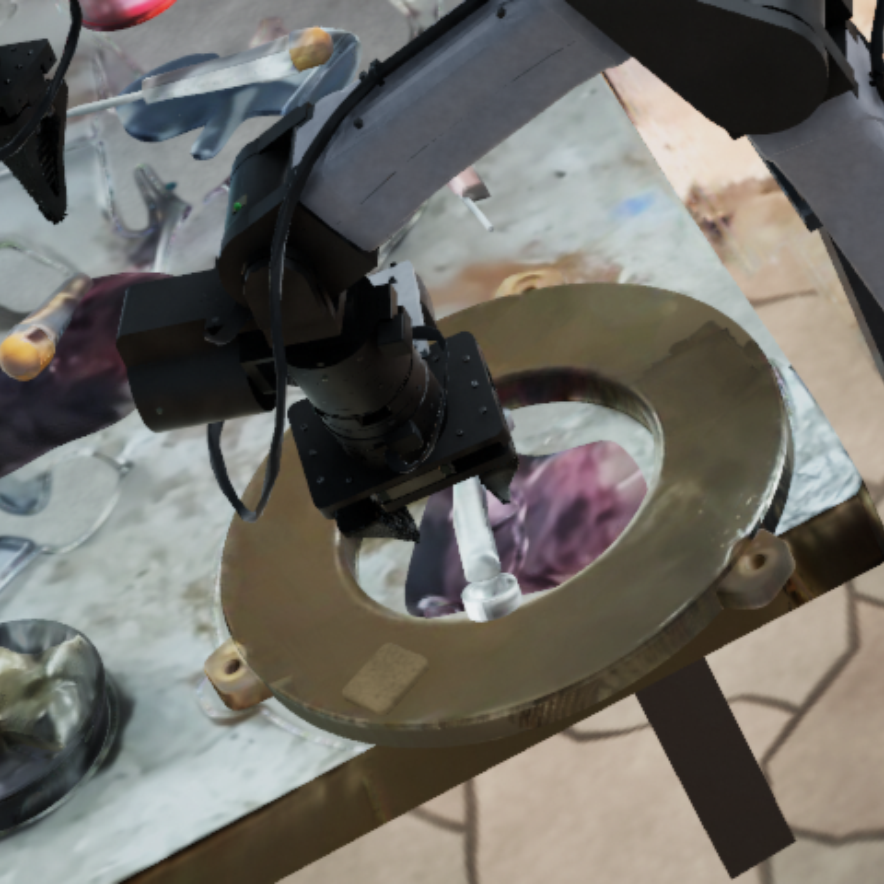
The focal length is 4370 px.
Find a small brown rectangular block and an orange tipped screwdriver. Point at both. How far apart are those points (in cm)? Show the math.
Small brown rectangular block: pixel (393, 676), depth ≈ 226.1 cm
Orange tipped screwdriver: pixel (37, 343), depth ≈ 254.2 cm
Difference across the image ≈ 28.3 cm
Depth difference = 254.2 - 226.1 = 28.1 cm
Total distance = sqrt(difference across the image^2 + depth difference^2) = sqrt(28.3^2 + 28.1^2) = 39.9 cm
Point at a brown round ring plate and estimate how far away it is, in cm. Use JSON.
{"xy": [297, 632], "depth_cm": 232.1}
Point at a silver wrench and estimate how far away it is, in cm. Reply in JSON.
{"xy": [477, 558], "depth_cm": 227.5}
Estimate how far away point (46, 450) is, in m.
2.547
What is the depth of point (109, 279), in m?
2.623
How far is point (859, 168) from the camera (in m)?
1.976
